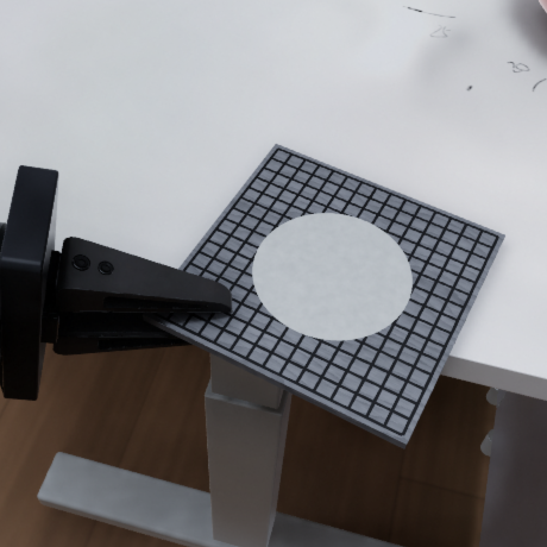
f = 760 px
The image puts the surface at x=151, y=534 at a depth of 98 cm.
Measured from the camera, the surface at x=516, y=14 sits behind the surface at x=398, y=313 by 15 cm.
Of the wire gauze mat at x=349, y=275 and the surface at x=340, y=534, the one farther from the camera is the surface at x=340, y=534.
